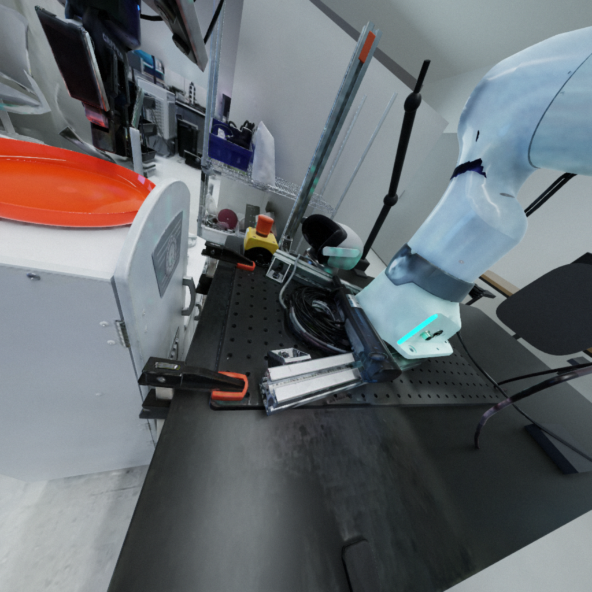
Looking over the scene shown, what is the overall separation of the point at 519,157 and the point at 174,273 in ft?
1.649

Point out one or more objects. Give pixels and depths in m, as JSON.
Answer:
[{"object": "light grey panel", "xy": [149, 326], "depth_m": 0.241}, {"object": "black cylinder", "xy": [369, 347], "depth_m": 0.267}, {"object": "headset", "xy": [342, 249], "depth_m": 0.428}]

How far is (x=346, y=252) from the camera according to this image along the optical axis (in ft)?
1.438

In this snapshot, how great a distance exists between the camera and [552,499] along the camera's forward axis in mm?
295

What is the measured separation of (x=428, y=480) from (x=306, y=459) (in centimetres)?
17.4

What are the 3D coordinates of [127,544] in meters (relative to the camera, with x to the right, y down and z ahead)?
(-0.121, 0.179, 0.135)

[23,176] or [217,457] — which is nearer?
[217,457]

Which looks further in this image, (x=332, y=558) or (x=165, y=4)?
(x=165, y=4)

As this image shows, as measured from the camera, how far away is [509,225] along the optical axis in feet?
0.718

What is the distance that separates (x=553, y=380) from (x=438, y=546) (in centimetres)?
21.5

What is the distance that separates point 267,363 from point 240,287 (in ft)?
0.532

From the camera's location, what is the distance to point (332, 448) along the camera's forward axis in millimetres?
230

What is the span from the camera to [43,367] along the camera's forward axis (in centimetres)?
21.3

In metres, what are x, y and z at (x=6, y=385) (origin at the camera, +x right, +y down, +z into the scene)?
(-0.343, 0.106, 0.222)

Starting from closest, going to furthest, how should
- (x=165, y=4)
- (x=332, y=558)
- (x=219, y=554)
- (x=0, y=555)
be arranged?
(x=219, y=554) → (x=332, y=558) → (x=165, y=4) → (x=0, y=555)

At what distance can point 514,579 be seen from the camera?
30.53 inches

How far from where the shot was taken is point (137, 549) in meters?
0.135

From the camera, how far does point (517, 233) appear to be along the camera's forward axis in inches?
8.77
